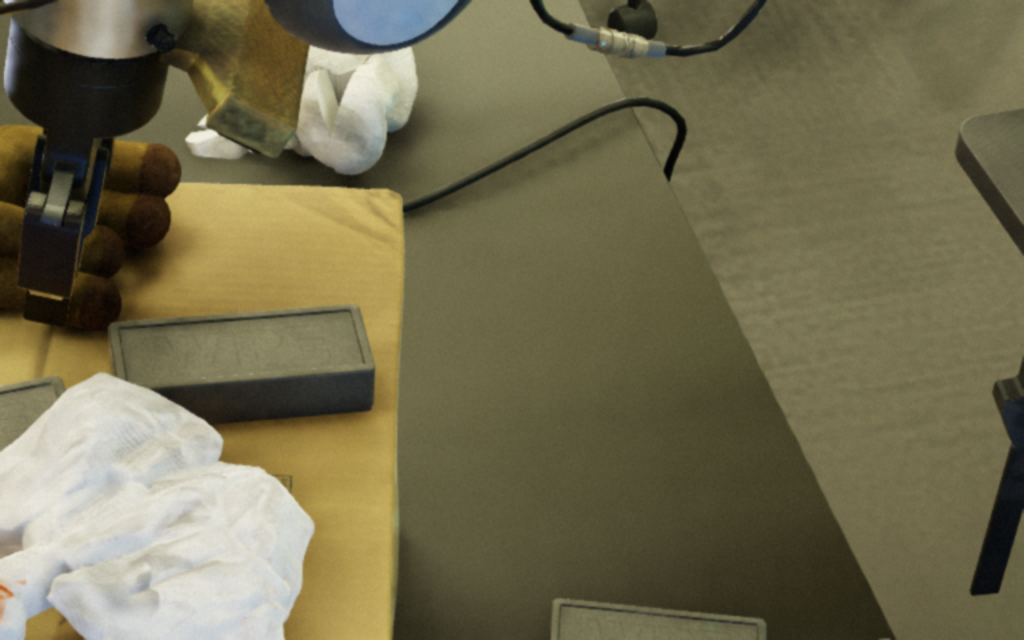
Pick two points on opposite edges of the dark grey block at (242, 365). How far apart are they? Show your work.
Actual size ≈ 5.6 cm
Endpoints: (238, 312), (247, 421)
Size in pixels = √((247 − 238)² + (421 − 312)²) = 109 px
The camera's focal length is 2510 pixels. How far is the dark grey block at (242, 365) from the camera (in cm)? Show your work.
Depth = focal length × actual size ÷ size in pixels = 2510 × 5.6 ÷ 109 = 129.0 cm
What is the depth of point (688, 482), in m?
1.586
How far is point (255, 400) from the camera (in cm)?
122.6
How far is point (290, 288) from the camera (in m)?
1.311
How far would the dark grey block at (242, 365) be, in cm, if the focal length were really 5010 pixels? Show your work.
Depth = focal length × actual size ÷ size in pixels = 5010 × 5.6 ÷ 109 = 257.4 cm
